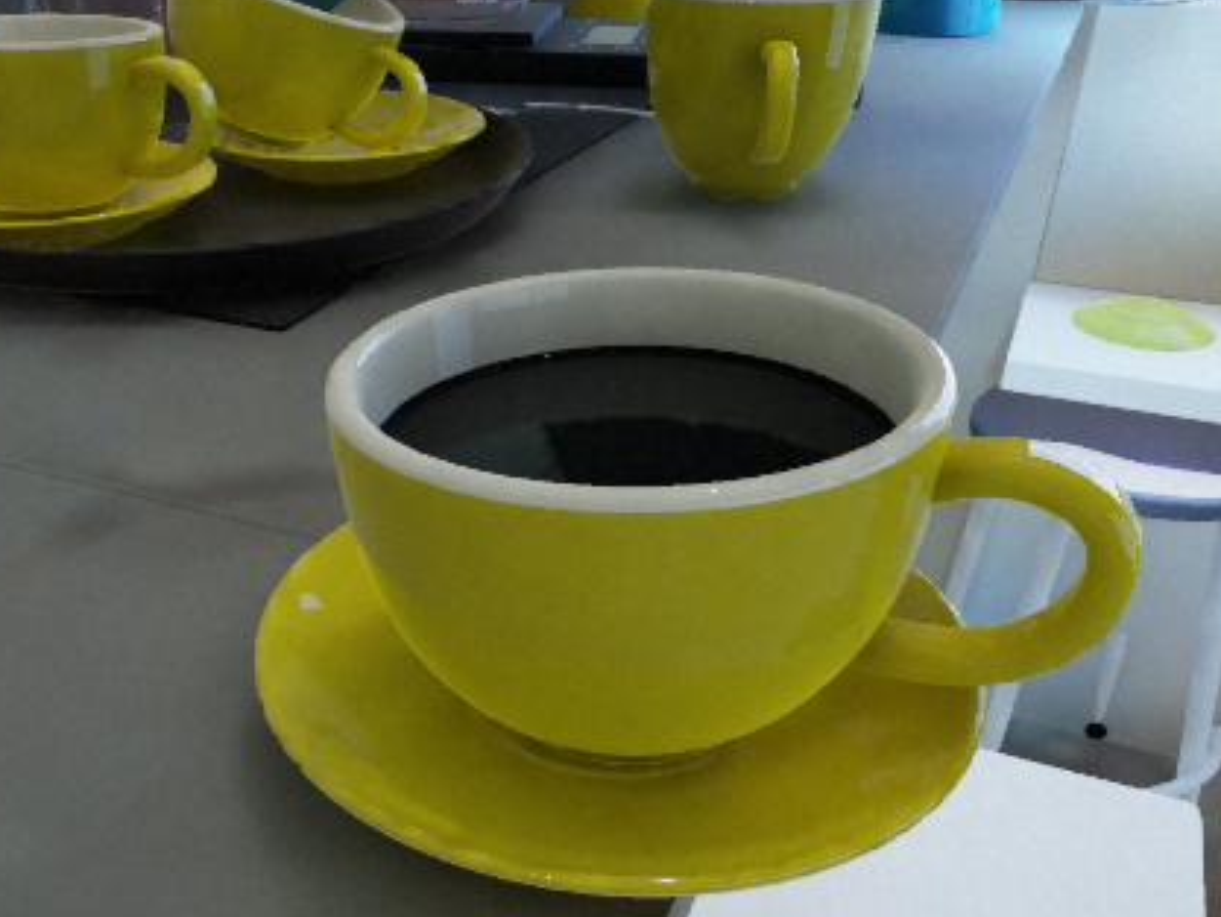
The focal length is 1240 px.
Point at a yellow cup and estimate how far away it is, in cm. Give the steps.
Position in the image: (288, 77)
Opposite edges: (167, 13), (427, 100)
Size in the image = √((427 - 167)² + (100 - 13)²) = 274 px
Physical size ≈ 10.8 cm
Distance = focal length × physical size / size in the image = 1240 × 10.8 / 274 = 48.9 cm
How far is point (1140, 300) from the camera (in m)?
1.20
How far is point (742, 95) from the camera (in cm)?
47.3
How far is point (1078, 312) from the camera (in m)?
1.21
